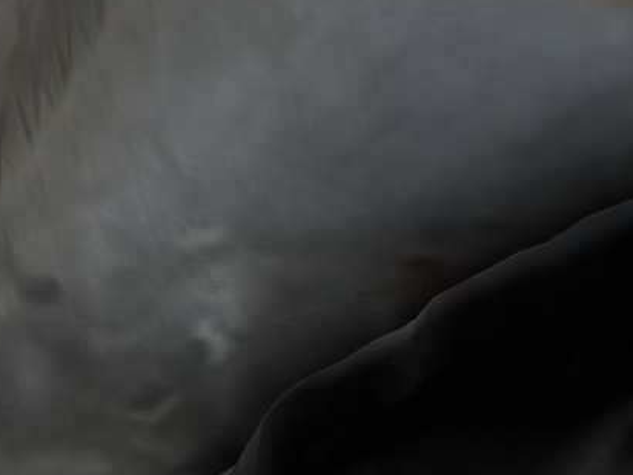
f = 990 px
In this image, the depth of the surface at (200, 112) is roughly eight centimetres.
Of the two, the surface at (0, 191) and the surface at (564, 100), the one nearest the camera is the surface at (564, 100).
Measured from the camera, the surface at (122, 192) is nine centimetres away.
The surface at (452, 248) is at a depth of nine centimetres.
The range from the camera to the surface at (277, 51) is seven centimetres.
